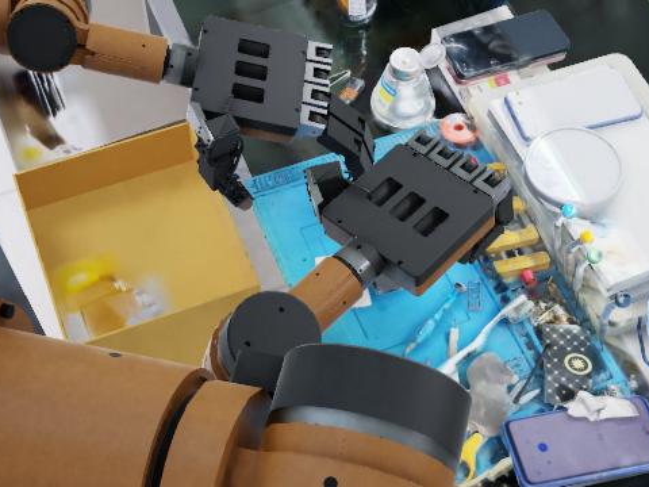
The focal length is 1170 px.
Q1. Give me the direct distance from the flat irregular grey sheet @ column 487, row 392 to the black phone @ column 486, row 57. Measure in feet. Reply in plain English.
A1. The vector from the flat irregular grey sheet @ column 487, row 392 to the black phone @ column 486, row 57 has a length of 1.4 feet.

Q2. i need the depth for the blue cased mobile phone @ column 545, row 455
Measure in feet. Reply in plain English.
A2. The camera is separated from the blue cased mobile phone @ column 545, row 455 by 4.0 feet.

Q3. What's the z-distance of the flat irregular grey sheet @ column 487, row 392 from the camera, in feet? Reply in plain English.
A3. The camera is separated from the flat irregular grey sheet @ column 487, row 392 by 4.1 feet.

